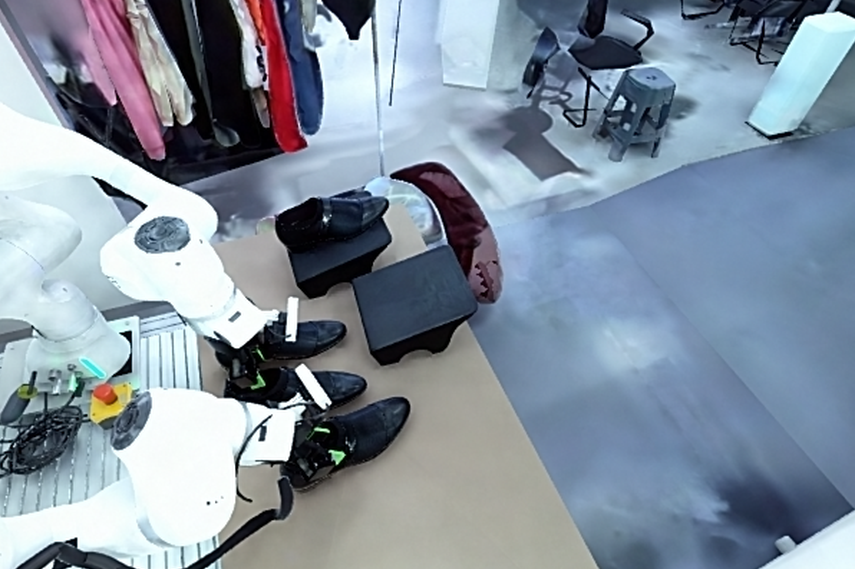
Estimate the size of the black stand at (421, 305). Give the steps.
True size ≈ 25.2 cm
Edges: (362, 328), (470, 287)
Apparent size = √((470 - 362)² + (328 - 287)²) = 116 px
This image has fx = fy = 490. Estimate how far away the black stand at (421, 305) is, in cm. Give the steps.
Depth = focal length × true size / apparent size = 490 × 25.2 / 116 = 106.4 cm
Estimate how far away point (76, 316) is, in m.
1.045
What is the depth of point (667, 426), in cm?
198.9
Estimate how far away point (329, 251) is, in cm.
118.6
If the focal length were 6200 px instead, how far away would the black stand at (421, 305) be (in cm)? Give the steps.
Depth = focal length × true size / apparent size = 6200 × 25.2 / 116 = 1346.9 cm
